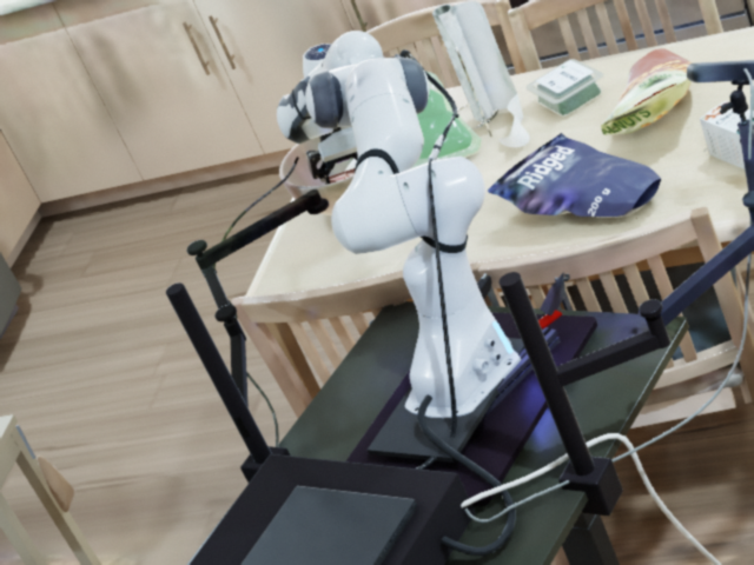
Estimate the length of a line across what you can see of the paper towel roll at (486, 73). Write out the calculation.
Actual size ≈ 11.3 cm
Edge pixels: (460, 84), (506, 66)
Size in the image = √((506 - 460)² + (84 - 66)²) = 49 px
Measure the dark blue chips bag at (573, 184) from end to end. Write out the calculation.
Actual size ≈ 26.3 cm
Edge pixels: (517, 162), (638, 209)
Size in the image = √((638 - 517)² + (209 - 162)²) = 130 px
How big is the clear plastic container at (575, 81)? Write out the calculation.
Actual size ≈ 14.3 cm
Edge pixels: (540, 103), (597, 69)
Size in the image = √((597 - 540)² + (103 - 69)²) = 66 px
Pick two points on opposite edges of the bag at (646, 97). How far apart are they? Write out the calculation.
Actual size ≈ 10.1 cm
Edge pixels: (626, 87), (670, 109)
Size in the image = √((670 - 626)² + (109 - 87)²) = 49 px
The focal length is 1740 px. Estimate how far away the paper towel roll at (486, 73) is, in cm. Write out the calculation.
Distance = focal length × actual size / size in the image = 1740 × 11.3 / 49 = 401.3 cm
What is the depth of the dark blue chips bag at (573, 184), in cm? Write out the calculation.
Distance = focal length × actual size / size in the image = 1740 × 26.3 / 130 = 352.0 cm
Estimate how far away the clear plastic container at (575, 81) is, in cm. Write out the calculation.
Distance = focal length × actual size / size in the image = 1740 × 14.3 / 66 = 377.0 cm
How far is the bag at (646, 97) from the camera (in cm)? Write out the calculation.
Distance = focal length × actual size / size in the image = 1740 × 10.1 / 49 = 358.7 cm
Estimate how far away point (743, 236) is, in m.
2.66
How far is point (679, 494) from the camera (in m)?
3.78
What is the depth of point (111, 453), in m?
4.71
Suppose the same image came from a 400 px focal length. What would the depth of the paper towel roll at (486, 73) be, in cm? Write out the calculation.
Distance = focal length × actual size / size in the image = 400 × 11.3 / 49 = 92.2 cm
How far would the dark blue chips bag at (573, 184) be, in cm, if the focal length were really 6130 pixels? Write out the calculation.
Distance = focal length × actual size / size in the image = 6130 × 26.3 / 130 = 1240.1 cm
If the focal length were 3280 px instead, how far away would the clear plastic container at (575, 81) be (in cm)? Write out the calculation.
Distance = focal length × actual size / size in the image = 3280 × 14.3 / 66 = 710.7 cm
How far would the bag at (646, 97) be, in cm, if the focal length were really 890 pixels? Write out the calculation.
Distance = focal length × actual size / size in the image = 890 × 10.1 / 49 = 183.4 cm
